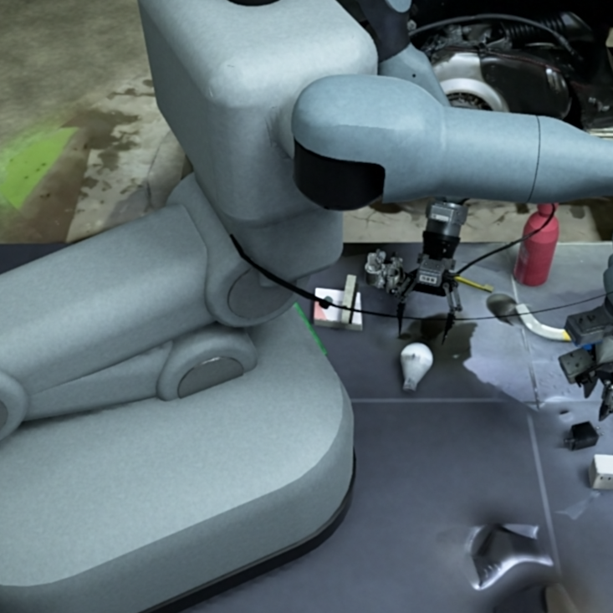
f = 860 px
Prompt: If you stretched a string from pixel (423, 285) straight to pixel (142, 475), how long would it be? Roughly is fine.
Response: 0.6 m.

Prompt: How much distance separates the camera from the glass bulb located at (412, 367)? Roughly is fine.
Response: 1.5 m.

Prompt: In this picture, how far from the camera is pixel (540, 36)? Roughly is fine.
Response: 1.8 m.

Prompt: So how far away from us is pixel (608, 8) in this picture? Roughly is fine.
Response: 1.7 m.

